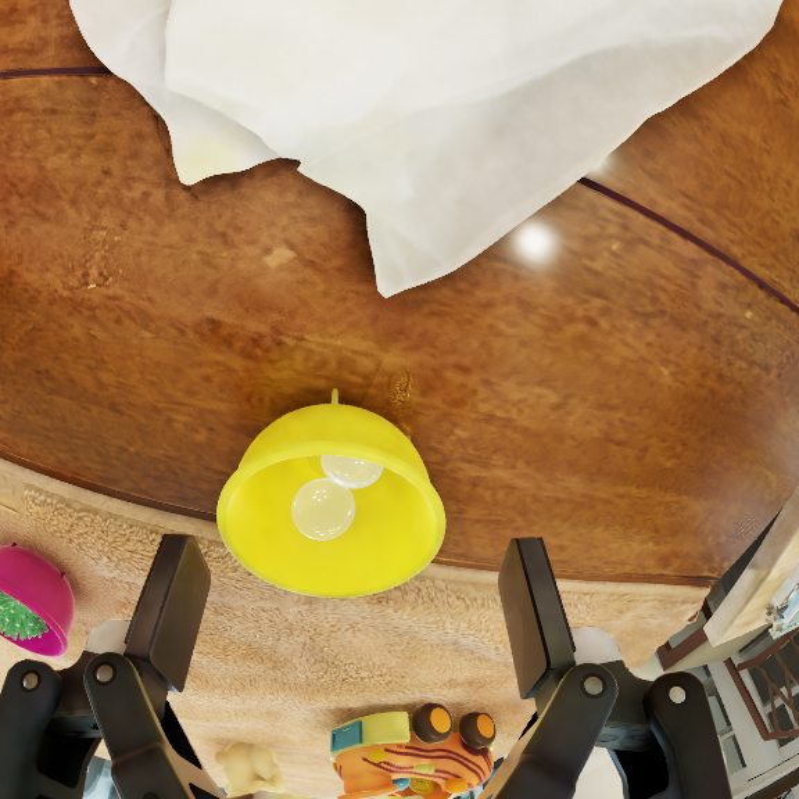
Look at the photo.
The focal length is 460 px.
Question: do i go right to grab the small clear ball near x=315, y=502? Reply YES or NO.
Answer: NO

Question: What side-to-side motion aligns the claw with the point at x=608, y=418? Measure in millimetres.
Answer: 84 to the right

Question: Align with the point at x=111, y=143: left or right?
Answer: left

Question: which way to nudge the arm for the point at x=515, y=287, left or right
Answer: right

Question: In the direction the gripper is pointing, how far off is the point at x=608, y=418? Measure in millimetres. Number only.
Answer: 31

